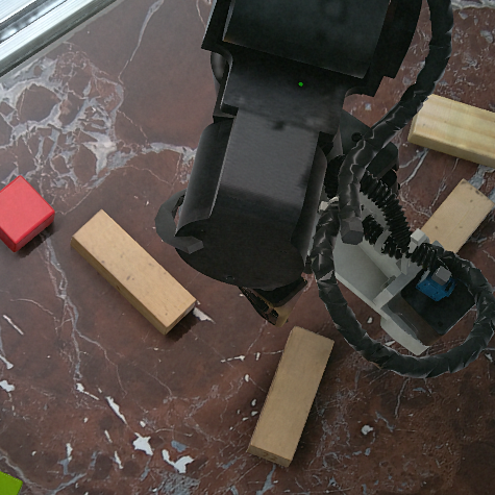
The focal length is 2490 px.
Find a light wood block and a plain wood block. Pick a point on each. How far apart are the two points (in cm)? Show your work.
Light wood block: pixel (458, 132), depth: about 144.7 cm
Plain wood block: pixel (129, 271), depth: about 138.9 cm
Gap in the image plane: about 20.5 cm
Depth gap = 144.7 - 138.9 = 5.8 cm
Total distance = sqrt(gap in the image plane^2 + depth gap^2) = sqrt(20.5^2 + 5.8^2) = 21.3 cm
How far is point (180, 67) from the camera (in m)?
1.451
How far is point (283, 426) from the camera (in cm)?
137.1
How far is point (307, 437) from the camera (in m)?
1.386
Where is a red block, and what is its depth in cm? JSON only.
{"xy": [16, 221], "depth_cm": 138.8}
